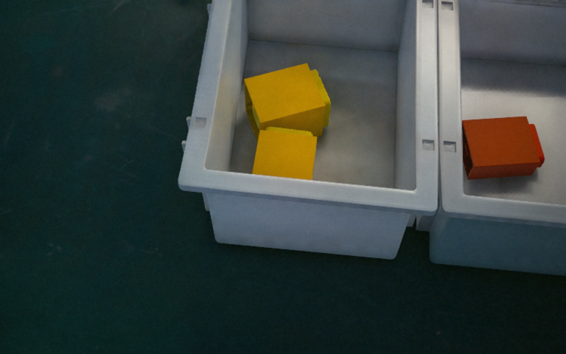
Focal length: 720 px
**Question:** Identify the one closer to the camera: the spot at column 545, row 211 or the spot at column 162, row 307.
**Answer:** That's the spot at column 545, row 211.

**Question:** Can you tell how far the orange-red toy brick at column 500, row 136 is from the camera?
**Answer:** About 41.7 cm.

**Question:** closer to camera: the spot at column 536, row 23 or the spot at column 158, row 324?
**Answer:** The spot at column 158, row 324, it seems.

**Question:** Camera-to-spot at column 175, row 264 range?
**Answer:** Depth: 39.5 cm.

**Question:** Can you measure the spot at column 175, row 264 to the orange-red toy brick at column 500, row 136?
**Answer:** Approximately 19.9 cm.

**Question:** Depth reading at the spot at column 548, row 339?
**Answer:** 37.9 cm, roughly.

